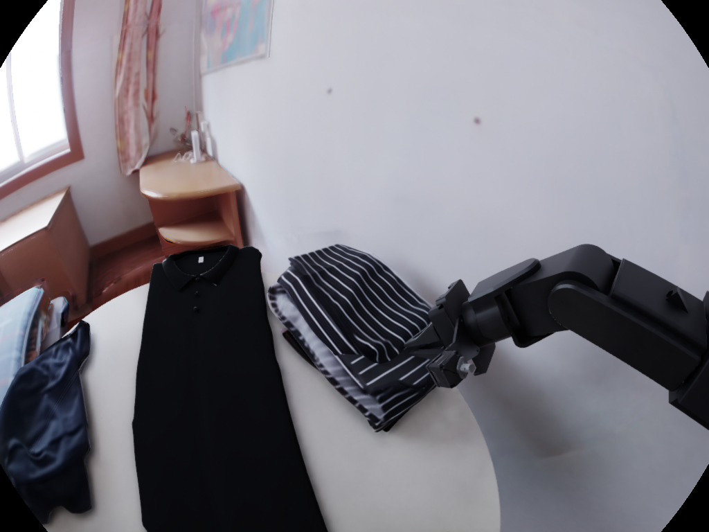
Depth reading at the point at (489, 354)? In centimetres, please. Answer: 29.5 cm, roughly.
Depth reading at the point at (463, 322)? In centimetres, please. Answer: 27.6 cm, roughly.
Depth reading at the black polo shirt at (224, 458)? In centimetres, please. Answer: 26.2 cm, roughly.
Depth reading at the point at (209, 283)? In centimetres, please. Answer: 49.7 cm, roughly.
